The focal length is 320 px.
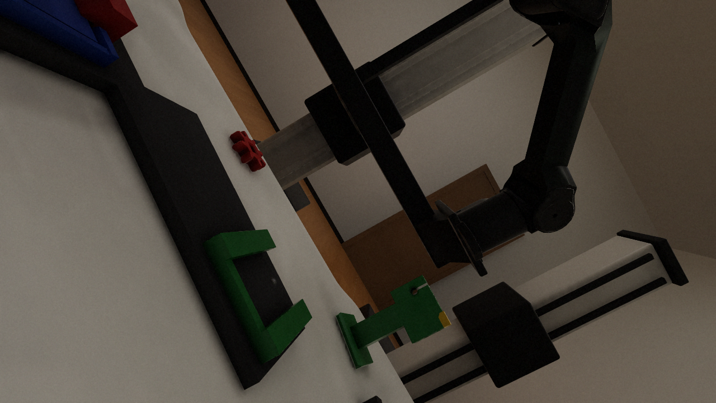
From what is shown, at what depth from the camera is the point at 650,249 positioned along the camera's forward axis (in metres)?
0.800

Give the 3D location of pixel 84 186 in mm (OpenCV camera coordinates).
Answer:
(-101, -6, 117)

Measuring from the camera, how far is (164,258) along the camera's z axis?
5.32 inches

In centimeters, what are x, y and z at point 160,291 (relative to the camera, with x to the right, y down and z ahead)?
(-7.7, 3.5, 12.4)

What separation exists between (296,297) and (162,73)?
18.7 centimetres

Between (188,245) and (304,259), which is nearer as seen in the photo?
(188,245)

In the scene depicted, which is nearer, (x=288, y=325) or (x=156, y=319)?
(x=156, y=319)

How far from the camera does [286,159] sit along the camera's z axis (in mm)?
768

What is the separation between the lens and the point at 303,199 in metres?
1.146

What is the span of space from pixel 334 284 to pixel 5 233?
0.915 ft

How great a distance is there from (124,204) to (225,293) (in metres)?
0.057

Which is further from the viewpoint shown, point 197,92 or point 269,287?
point 197,92

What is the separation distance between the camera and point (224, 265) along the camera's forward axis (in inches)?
5.81

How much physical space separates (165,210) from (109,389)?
7.7 centimetres

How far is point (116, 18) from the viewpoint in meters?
0.151

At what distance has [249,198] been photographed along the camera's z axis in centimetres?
25.1

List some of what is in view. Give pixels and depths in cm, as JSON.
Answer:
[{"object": "pinion", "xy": [252, 155], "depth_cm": 27.8}, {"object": "green post", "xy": [425, 310], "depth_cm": 27.8}]

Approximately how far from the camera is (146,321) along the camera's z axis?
11.2 cm
